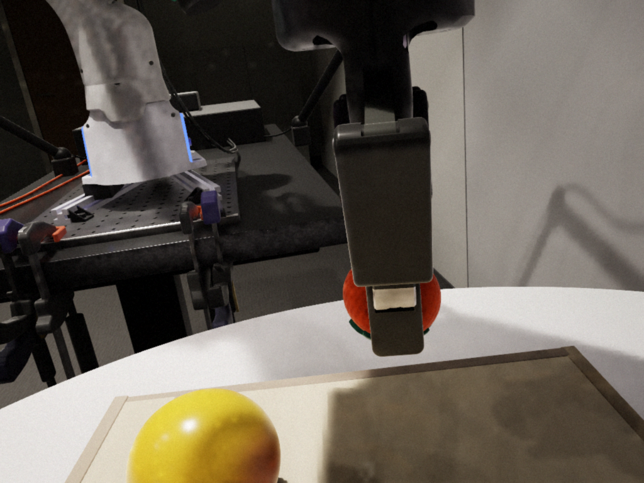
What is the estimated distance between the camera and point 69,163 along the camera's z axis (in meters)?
1.126

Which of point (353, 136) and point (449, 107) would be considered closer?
point (353, 136)

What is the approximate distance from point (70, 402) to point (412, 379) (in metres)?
0.279

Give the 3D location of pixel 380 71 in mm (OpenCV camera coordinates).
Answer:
(19, -55, 159)

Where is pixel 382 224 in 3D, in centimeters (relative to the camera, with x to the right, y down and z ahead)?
(1.9, -0.5, 15.1)

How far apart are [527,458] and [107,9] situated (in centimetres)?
69.8

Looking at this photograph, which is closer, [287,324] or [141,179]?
[287,324]

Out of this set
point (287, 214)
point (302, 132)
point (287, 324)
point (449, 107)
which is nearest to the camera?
point (287, 324)

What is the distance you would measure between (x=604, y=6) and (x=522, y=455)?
111.9cm

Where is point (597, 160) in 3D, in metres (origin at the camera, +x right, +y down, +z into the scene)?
(0.633, -0.187, 1.126)

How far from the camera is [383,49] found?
0.156 metres

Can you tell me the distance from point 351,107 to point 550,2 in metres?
1.287

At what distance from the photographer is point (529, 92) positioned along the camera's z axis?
1342 mm

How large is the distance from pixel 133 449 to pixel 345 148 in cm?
14.0

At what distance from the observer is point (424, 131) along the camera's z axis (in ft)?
0.438

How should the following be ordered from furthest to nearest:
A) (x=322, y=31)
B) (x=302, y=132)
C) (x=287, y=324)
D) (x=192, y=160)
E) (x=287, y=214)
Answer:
(x=302, y=132) → (x=192, y=160) → (x=287, y=214) → (x=287, y=324) → (x=322, y=31)

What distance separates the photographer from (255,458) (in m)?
0.182

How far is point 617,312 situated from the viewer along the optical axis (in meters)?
0.423

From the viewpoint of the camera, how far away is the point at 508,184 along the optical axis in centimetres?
152.9

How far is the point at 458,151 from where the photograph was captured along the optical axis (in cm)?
184.4

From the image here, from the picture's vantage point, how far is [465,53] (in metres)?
1.657

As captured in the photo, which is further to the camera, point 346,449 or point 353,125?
point 346,449

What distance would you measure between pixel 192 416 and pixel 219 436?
0.013 meters
